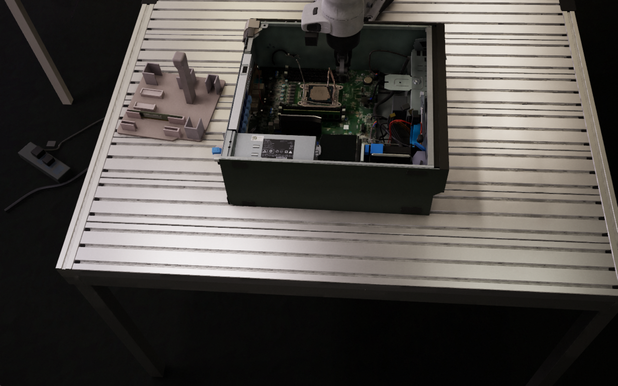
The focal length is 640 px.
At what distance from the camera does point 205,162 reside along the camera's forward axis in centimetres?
149.3

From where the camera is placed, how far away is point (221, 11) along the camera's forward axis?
70.21 inches

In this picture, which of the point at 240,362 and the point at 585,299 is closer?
the point at 585,299

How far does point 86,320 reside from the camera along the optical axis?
2129 mm

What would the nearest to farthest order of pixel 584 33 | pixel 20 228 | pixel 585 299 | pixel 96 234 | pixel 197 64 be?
pixel 585 299 → pixel 96 234 → pixel 197 64 → pixel 20 228 → pixel 584 33

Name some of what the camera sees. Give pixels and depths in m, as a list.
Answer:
- green memory stick (155, 116): 1.551 m
- grey parts holder tray (173, 98): 1.602 m

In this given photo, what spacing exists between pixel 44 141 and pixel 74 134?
124 millimetres

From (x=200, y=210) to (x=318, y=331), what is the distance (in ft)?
2.665

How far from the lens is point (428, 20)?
1.718 meters

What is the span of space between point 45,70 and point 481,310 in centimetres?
187.0

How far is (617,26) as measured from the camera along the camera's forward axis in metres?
2.759

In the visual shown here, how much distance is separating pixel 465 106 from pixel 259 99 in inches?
19.65

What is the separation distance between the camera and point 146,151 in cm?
152.1

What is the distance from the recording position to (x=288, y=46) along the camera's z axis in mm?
1557

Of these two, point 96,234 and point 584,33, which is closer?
point 96,234

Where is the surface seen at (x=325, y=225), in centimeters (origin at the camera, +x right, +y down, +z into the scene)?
(3.5, 7.1, 138.2)

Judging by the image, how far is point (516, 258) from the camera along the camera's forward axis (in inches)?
51.74

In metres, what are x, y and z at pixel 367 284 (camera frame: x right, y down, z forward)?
(0.120, 0.189, 1.306)
